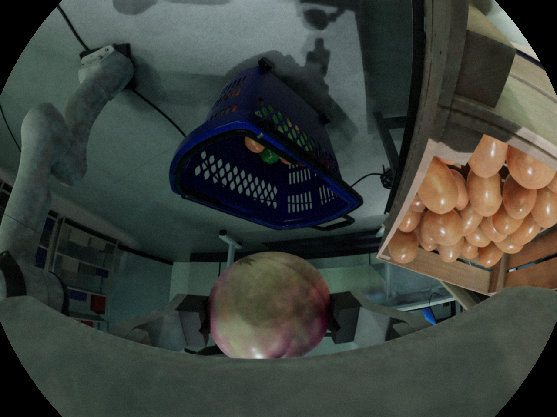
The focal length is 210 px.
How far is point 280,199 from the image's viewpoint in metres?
0.73

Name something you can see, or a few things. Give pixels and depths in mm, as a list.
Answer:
- onion [290, 315]: 64 mm
- blue shopping basket [222, 130]: 297 mm

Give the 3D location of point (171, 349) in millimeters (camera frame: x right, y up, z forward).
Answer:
(-40, -53, 58)

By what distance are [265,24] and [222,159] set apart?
40.8cm

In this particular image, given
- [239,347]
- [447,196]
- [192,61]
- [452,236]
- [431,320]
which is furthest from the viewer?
[431,320]

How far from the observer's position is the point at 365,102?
59.5 centimetres

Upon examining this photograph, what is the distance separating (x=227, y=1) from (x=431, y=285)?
1998 mm

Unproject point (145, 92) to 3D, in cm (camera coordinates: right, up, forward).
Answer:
(-45.9, 40.0, 53.3)

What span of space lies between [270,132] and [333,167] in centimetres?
28.0

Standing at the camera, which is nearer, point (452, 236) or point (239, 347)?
point (239, 347)

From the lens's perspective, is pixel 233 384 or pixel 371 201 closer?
pixel 233 384

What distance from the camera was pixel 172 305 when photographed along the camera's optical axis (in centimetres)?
6.7

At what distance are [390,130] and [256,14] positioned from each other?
62.8 cm

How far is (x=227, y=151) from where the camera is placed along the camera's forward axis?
0.61m

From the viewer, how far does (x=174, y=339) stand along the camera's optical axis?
60 millimetres

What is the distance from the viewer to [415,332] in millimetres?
37

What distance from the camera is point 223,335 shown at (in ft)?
0.21

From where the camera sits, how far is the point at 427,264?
389 mm
